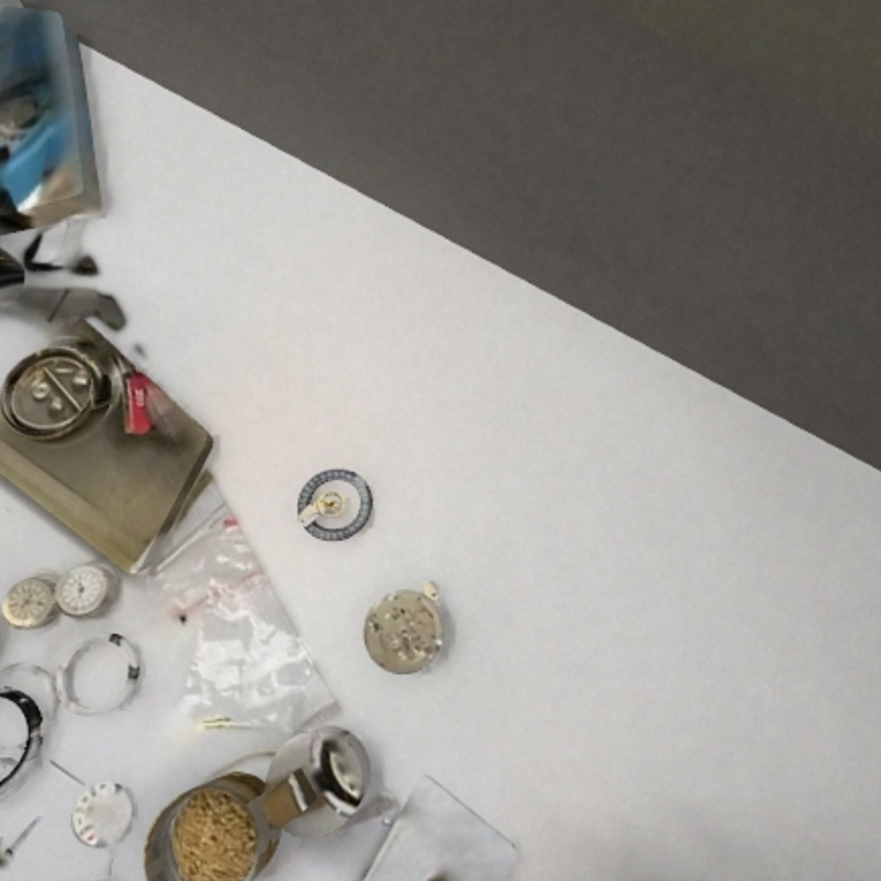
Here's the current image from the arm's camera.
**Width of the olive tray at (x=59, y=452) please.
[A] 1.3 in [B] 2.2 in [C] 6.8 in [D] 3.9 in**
B

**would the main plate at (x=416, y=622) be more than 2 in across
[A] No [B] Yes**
A

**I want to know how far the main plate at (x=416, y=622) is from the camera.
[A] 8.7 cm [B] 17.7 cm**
B

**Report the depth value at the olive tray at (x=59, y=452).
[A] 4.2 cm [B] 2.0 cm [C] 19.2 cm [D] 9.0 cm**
C

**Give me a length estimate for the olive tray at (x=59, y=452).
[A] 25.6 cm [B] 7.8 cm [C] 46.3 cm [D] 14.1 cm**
B

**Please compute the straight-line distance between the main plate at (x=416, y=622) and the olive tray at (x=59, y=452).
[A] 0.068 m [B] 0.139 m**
B

